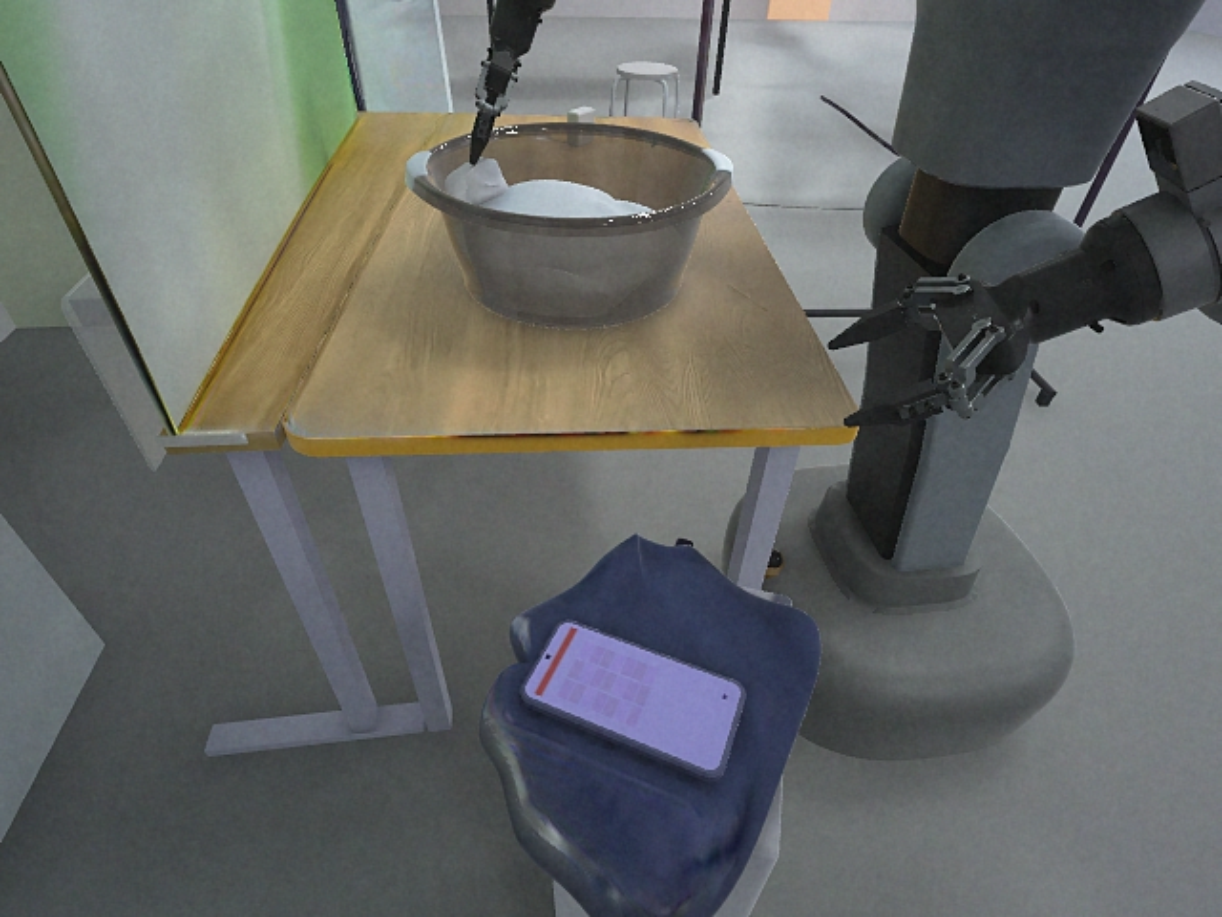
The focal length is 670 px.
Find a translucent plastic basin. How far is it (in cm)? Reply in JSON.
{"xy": [501, 274], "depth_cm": 76.3}
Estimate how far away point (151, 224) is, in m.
0.625
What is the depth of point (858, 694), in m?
1.012
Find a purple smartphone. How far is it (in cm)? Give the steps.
Location: (684, 721)
Opposite edges: (538, 655), (734, 737)
Size in the image = √((734 − 538)² + (737 − 655)²) = 212 px
Actual size ≈ 16.0 cm
Depth = focal length × actual size ÷ size in the image = 670 × 16.0 ÷ 212 = 50.6 cm
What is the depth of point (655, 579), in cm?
60.1
